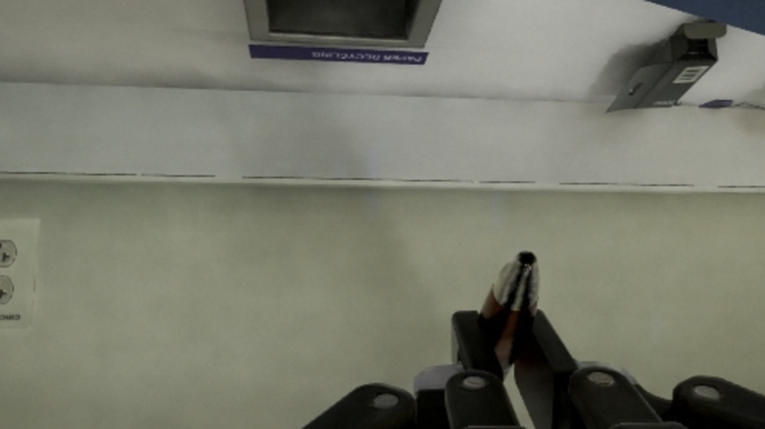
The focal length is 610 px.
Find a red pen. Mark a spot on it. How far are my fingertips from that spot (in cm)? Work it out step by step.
Where the fingertips would meet: pixel (495, 343), depth ≈ 17.0 cm
Red pen: pixel (505, 328), depth ≈ 14.3 cm
Ahead = object depth - fingertip depth = 14.3 - 17.0 = -2.7 cm
Right of the fingertips ≈ -0.3 cm
Down from the fingertips ≈ -0.8 cm
Straight-line distance = √(ahead² + right² + down²) = √((-2.7)² + (-0.3)² + (-0.8)²) = 2.8 cm
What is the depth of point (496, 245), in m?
0.712
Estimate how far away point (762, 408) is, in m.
0.112
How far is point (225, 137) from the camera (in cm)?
66.9
